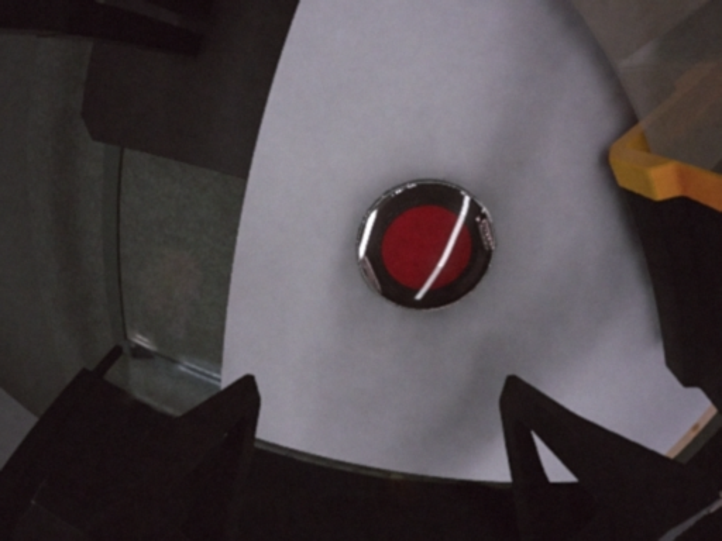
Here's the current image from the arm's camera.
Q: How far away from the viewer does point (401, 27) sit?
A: roughly 4.3 in
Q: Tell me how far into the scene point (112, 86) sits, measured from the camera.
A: roughly 21.6 in
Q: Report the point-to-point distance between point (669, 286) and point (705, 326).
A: roughly 1.2 in
